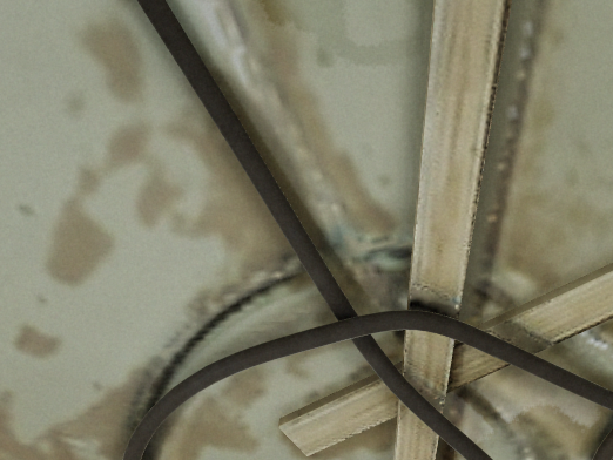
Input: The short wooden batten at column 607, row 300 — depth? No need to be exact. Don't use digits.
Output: Twenty-nine centimetres.
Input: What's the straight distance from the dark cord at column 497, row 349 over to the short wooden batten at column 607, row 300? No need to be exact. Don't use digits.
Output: Five centimetres.
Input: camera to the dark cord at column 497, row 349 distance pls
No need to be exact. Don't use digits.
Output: Twenty-nine centimetres.
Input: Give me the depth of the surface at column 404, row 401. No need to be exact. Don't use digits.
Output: Thirty centimetres.
